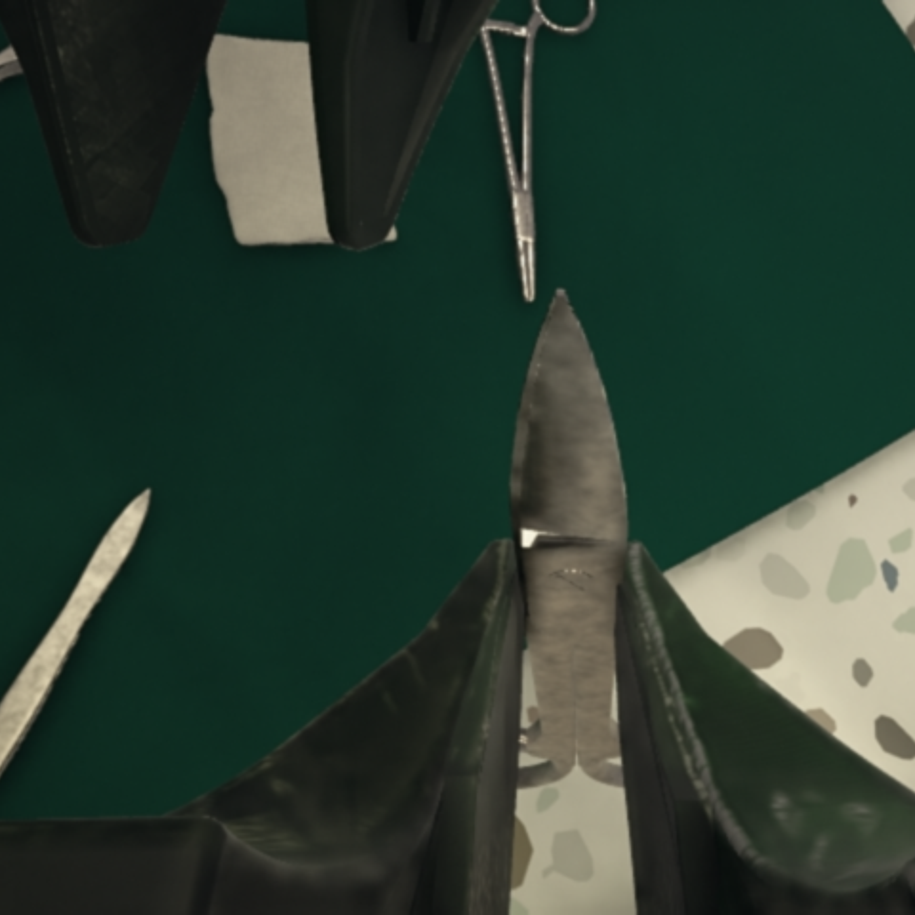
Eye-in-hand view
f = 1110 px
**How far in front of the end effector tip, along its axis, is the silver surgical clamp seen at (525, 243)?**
The approach depth from the fingertips to the silver surgical clamp seen at (525, 243) is about 21.0 centimetres.

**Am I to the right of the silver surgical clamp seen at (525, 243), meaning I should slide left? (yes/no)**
yes

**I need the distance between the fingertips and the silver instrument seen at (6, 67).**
The silver instrument seen at (6, 67) lies roughly 29.5 centimetres from the fingertips.

